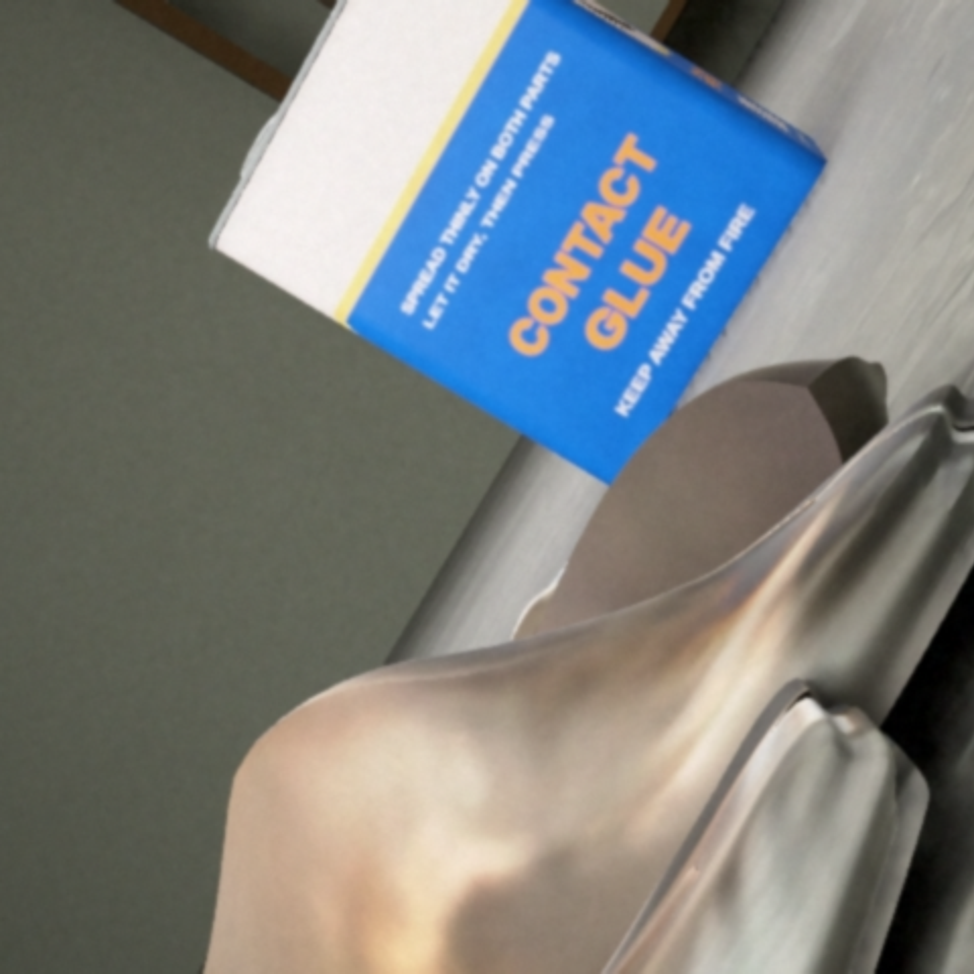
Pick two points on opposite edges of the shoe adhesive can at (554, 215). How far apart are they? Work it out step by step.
Actual size ≈ 26.7 cm
Opposite edges: (302, 65), (728, 319)
Size in the image = √((728 − 302)² + (319 − 65)²) = 496 px
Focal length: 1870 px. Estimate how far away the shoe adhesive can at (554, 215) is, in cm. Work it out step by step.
Distance from the camera = focal length × actual size / size in the image = 1870 × 26.7 / 496 = 100.7 cm
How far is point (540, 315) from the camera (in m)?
1.031
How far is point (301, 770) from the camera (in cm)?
36.1
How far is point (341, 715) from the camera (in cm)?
36.0
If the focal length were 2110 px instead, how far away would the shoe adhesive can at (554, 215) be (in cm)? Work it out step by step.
Distance from the camera = focal length × actual size / size in the image = 2110 × 26.7 / 496 = 113.6 cm
